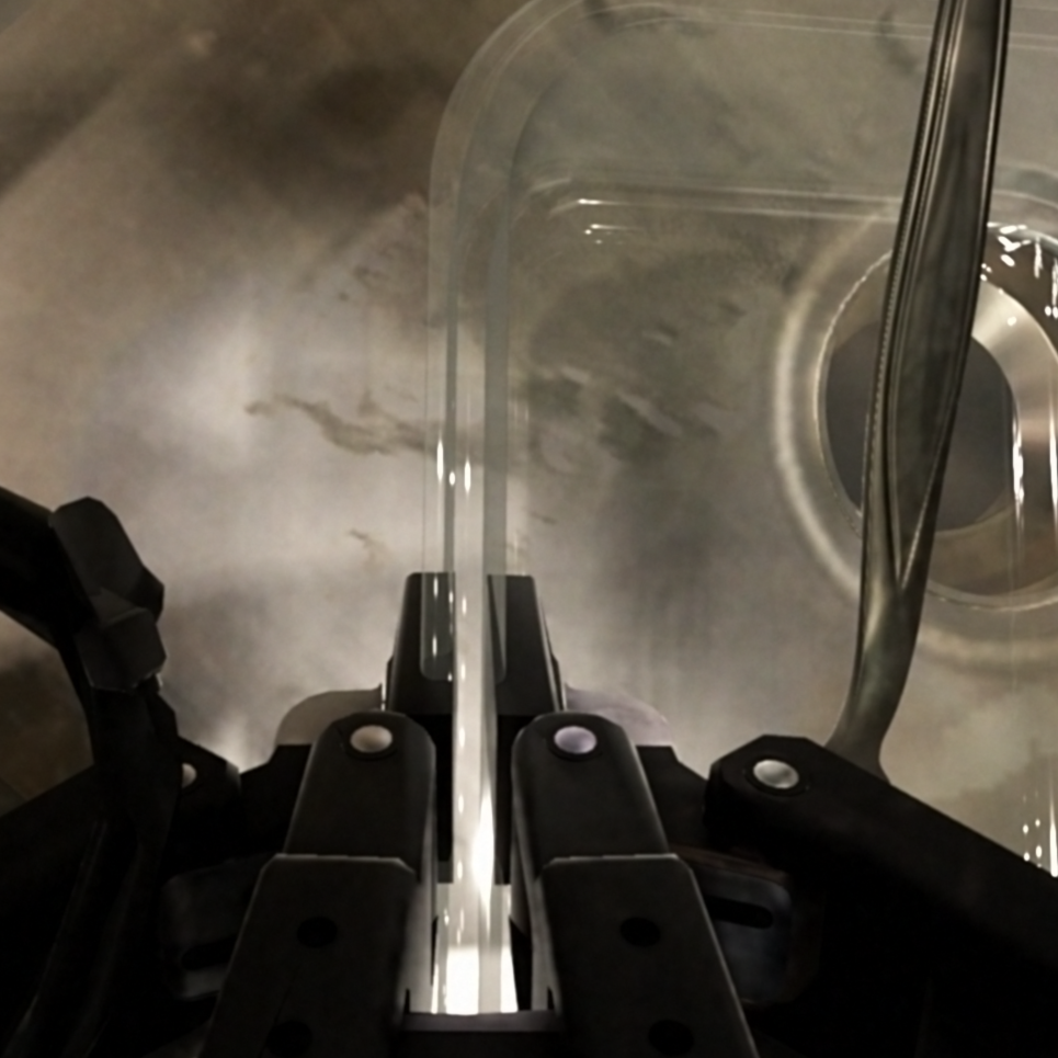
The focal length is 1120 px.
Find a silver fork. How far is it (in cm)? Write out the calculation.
Position in the image: (916, 334)
Edge pixels: (878, 329), (970, 346)
Apparent size = √((970 - 878)² + (346 - 329)²) = 94 px
Real size ≈ 1.3 cm
Depth = focal length · real size / apparent size = 1120 · 1.3 / 94 = 15.5 cm
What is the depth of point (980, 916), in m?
0.09
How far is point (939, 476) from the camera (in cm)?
15.1
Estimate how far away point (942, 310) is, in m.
0.14
